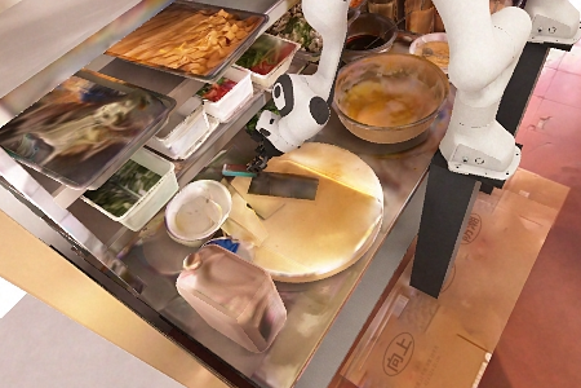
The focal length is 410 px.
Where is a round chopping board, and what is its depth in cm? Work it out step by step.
Position in the image: (336, 237)
Endpoints: (262, 224), (381, 192)
Size in pixels = sqrt((381 - 262)^2 + (224 - 192)^2) = 123 px
Physical size ≈ 37.2 cm
Depth = focal length * physical size / size in pixels = 410 * 37.2 / 123 = 124.0 cm
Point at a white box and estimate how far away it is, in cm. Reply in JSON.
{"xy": [164, 193], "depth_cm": 105.3}
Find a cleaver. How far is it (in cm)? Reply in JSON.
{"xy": [276, 184], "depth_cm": 129.1}
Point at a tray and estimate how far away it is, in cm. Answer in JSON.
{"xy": [96, 184], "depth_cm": 82.9}
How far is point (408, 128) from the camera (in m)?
1.26
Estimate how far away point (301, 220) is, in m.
1.21
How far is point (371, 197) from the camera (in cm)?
123.1
